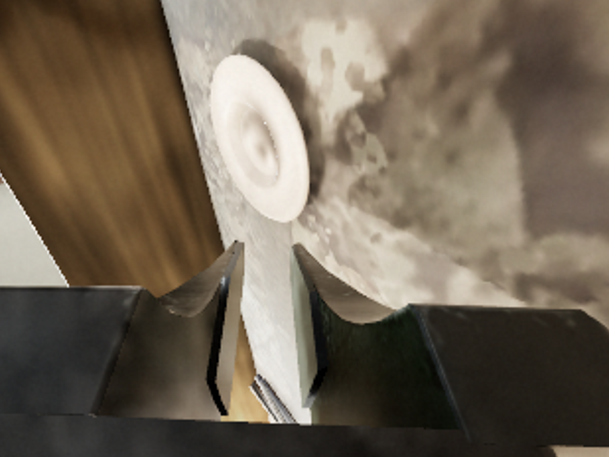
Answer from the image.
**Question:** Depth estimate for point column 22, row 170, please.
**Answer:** roughly 0.193 m

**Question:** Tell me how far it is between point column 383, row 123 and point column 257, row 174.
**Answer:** roughly 0.102 m

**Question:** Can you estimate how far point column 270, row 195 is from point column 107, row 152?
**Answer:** roughly 0.159 m

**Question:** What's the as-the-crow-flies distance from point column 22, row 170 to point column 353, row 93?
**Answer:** roughly 0.247 m

